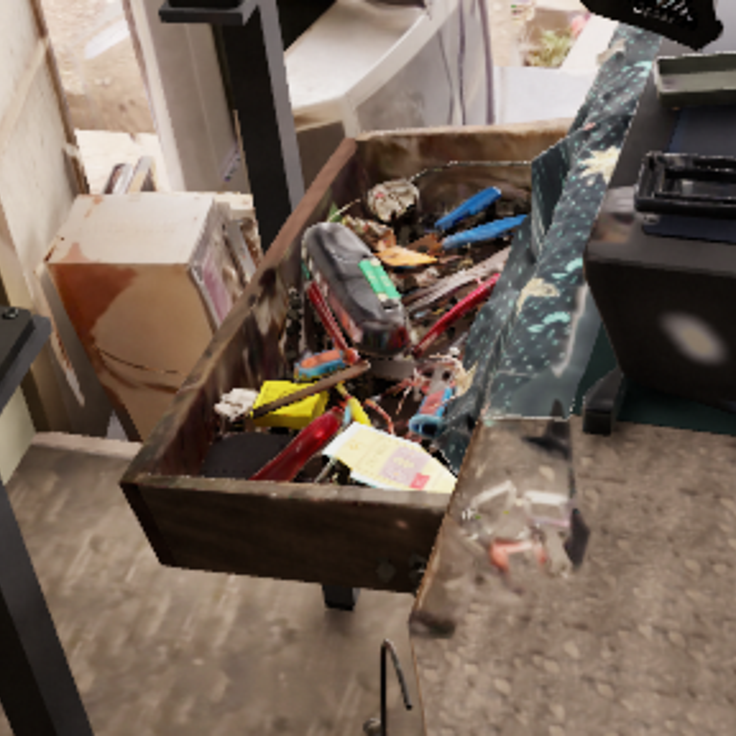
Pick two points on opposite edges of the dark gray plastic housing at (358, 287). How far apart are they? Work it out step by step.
Physical size: about 5.2 cm
Endpoints: (329, 306), (385, 271)
Apparent size = sqrt((385 - 329)^2 + (306 - 271)^2) = 66 px
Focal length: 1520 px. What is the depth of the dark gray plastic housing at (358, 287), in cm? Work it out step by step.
Distance = focal length * physical size / apparent size = 1520 * 5.2 / 66 = 119.8 cm
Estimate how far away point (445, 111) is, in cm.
277.0
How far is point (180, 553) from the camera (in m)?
1.139
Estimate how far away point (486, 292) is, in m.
1.204
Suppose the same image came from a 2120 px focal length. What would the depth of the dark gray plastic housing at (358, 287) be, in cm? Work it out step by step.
Distance = focal length * physical size / apparent size = 2120 * 5.2 / 66 = 167.0 cm
